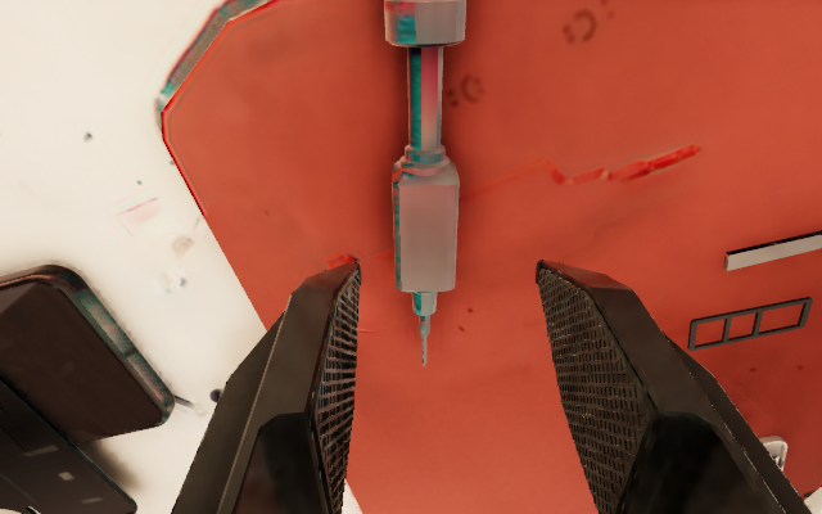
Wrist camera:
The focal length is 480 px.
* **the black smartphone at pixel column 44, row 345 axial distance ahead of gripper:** 2.9 centimetres
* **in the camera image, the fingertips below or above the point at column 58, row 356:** Above
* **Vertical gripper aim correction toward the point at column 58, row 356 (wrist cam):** Down
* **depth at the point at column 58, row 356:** 16.0 centimetres
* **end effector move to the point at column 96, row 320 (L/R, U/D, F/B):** Left by 10.9 centimetres / down by 3.9 centimetres / forward by 3.1 centimetres
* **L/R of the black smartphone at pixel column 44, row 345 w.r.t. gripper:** Left
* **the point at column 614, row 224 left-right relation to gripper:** Right
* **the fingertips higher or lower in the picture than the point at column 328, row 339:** Higher
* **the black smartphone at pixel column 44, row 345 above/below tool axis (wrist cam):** Down by 4.8 centimetres
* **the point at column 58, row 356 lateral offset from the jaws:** Left by 12.6 centimetres
